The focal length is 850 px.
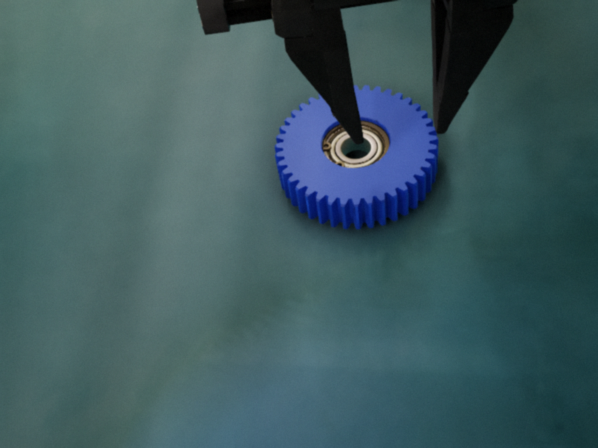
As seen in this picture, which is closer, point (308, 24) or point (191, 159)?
point (308, 24)

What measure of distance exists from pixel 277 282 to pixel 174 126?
0.415 feet

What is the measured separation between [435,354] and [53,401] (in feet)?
0.57

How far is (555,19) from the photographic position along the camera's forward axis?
1.664ft

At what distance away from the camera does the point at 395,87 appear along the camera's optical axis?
48.7 cm

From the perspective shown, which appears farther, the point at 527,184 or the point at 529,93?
the point at 529,93

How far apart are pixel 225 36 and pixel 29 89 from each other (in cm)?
12.4

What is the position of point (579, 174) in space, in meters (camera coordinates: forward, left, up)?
(0.436, -0.143, 0.025)

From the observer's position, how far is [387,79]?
1.613 ft

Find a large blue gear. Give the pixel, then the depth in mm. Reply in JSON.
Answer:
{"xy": [409, 153], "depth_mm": 429}

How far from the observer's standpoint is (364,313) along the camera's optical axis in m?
0.40

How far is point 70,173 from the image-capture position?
0.47m

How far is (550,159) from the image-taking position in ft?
1.46

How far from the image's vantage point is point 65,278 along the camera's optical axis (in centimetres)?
43.1

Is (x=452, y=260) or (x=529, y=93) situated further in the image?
(x=529, y=93)

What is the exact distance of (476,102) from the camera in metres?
0.47

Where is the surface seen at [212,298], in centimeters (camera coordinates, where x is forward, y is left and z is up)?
(41.4, 4.2, -3.6)

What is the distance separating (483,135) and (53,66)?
266 millimetres
